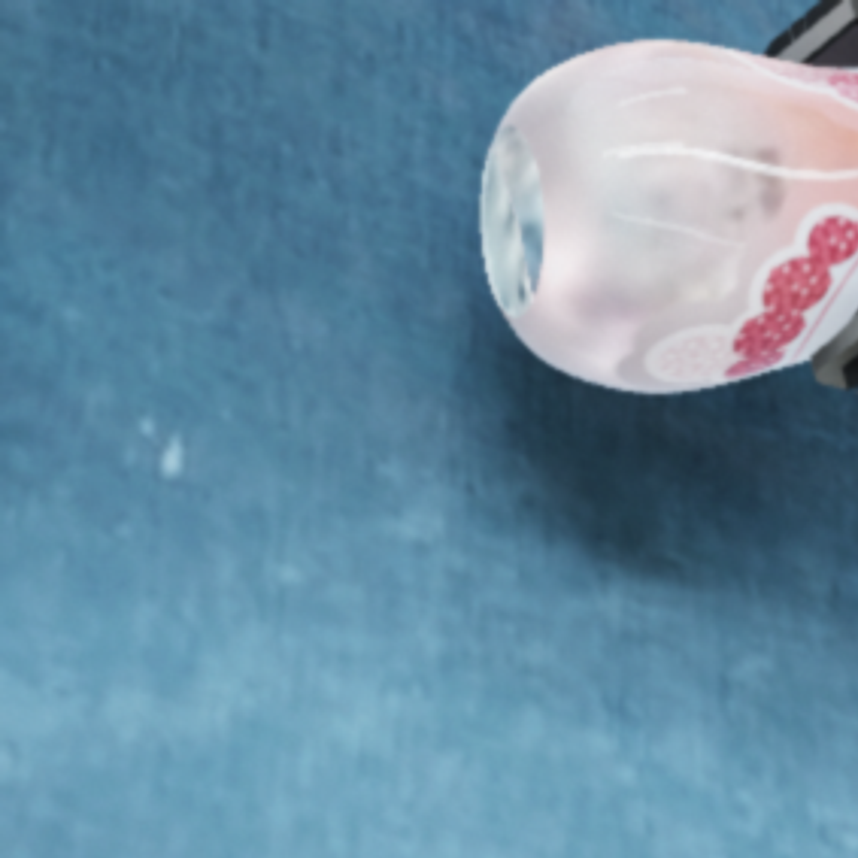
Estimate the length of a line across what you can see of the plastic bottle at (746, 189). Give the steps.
Real size ≈ 6.3 cm
Edges: (740, 378), (751, 54)
Size in pixels = √((751 − 740)² + (378 − 54)²) = 324 px
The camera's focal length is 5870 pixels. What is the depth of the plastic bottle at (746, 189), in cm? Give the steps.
Depth = focal length × real size ÷ size in pixels = 5870 × 6.3 ÷ 324 = 114.1 cm
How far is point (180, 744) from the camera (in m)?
1.099
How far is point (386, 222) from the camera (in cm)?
119.3
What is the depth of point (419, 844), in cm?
111.6
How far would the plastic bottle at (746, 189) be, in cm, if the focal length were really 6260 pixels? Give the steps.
Depth = focal length × real size ÷ size in pixels = 6260 × 6.3 ÷ 324 = 121.7 cm
